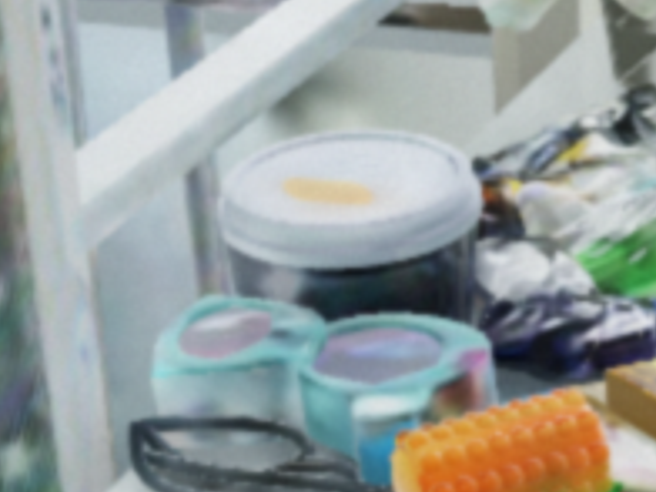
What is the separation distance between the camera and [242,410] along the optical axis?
0.818m

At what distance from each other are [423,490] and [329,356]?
3.91 inches

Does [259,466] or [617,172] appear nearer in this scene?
[259,466]

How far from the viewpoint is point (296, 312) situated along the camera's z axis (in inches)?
33.22

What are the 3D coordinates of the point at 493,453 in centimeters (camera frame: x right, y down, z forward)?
(5.0, 6.3, 74.2)

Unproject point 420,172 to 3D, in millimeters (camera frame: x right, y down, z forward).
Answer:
(33, -26, 878)

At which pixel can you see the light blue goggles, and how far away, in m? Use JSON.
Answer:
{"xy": [386, 359], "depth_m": 0.816}

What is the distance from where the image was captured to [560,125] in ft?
3.388

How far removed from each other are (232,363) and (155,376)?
0.085 feet

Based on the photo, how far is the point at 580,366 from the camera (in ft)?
2.748

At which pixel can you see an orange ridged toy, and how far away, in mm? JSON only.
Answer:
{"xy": [470, 476], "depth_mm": 738}

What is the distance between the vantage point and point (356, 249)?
837 mm

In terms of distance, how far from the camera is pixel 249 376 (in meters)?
0.813

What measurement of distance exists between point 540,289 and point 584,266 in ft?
0.143

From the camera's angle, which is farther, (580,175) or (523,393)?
(580,175)

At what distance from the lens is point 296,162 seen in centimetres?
89.5

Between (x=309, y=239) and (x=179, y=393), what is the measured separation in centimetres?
7.0

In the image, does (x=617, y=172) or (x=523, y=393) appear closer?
(x=523, y=393)

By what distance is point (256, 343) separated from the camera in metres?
0.832
